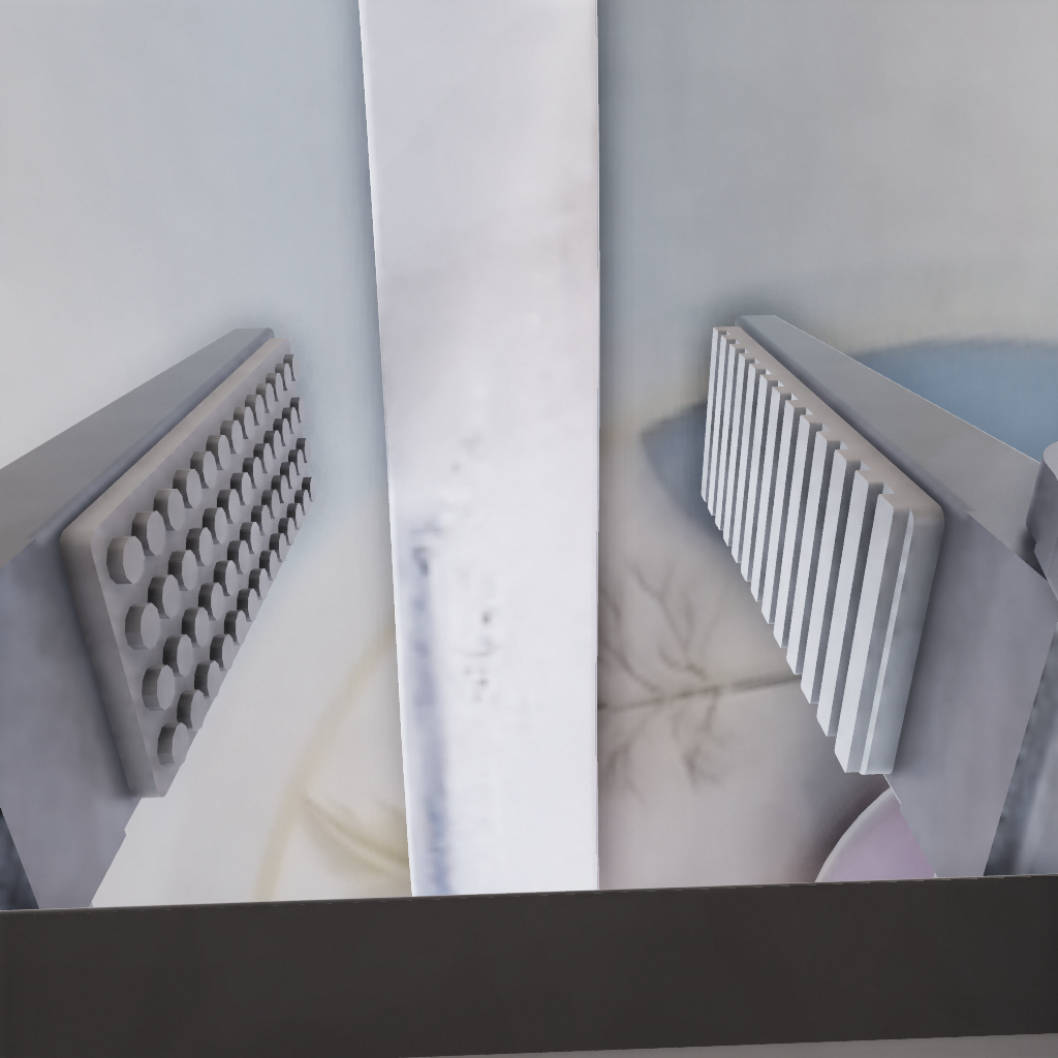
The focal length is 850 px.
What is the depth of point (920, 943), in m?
0.025
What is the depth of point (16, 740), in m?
0.048
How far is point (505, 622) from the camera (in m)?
0.110
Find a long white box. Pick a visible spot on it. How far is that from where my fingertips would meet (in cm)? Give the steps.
Where the fingertips would meet: at (508, 416), depth ≈ 10.6 cm
Long white box: at (494, 330), depth ≈ 10.1 cm
Forward = object depth - fingertip depth = 10.1 - 10.6 = -0.5 cm
Right of the fingertips ≈ -0.2 cm
Down from the fingertips ≈ -1.0 cm
Straight-line distance = sqrt(forward^2 + right^2 + down^2) = sqrt((-0.5)^2 + (-0.2)^2 + (-1.0)^2) = 1.1 cm
